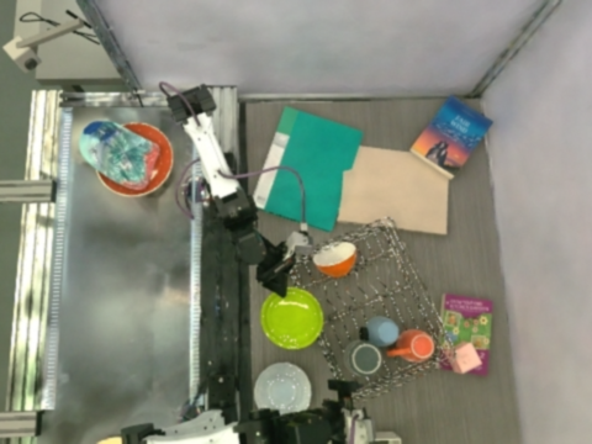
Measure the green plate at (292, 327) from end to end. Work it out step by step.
True size ≈ 15.2 cm
Edges: (260, 318), (323, 318)
Apparent size = 323 - 260 = 63 px
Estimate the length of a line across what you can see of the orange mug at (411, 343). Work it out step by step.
True size ≈ 7.9 cm
Edges: (408, 359), (415, 329)
Apparent size = √((415 - 408)² + (359 - 329)²) = 31 px
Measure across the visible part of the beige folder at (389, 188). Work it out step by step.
True size ≈ 30.2 cm
Edges: (342, 183), (447, 196)
Apparent size = √((447 - 342)² + (196 - 183)²) = 106 px
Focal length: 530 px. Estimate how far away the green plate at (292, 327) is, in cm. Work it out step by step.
Distance = focal length × true size / apparent size = 530 × 15.2 / 63 = 127.9 cm
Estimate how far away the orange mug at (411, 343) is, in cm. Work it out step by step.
Distance = focal length × true size / apparent size = 530 × 7.9 / 31 = 135.1 cm
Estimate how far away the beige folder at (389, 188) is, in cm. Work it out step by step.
Distance = focal length × true size / apparent size = 530 × 30.2 / 106 = 151.0 cm
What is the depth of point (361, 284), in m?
1.47
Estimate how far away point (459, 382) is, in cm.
142.6
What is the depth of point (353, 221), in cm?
148.9
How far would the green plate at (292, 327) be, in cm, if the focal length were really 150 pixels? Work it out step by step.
Distance = focal length × true size / apparent size = 150 × 15.2 / 63 = 36.2 cm
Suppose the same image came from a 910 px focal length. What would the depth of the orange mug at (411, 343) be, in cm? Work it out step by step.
Distance = focal length × true size / apparent size = 910 × 7.9 / 31 = 231.9 cm
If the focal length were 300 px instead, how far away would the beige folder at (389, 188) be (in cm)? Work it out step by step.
Distance = focal length × true size / apparent size = 300 × 30.2 / 106 = 85.5 cm
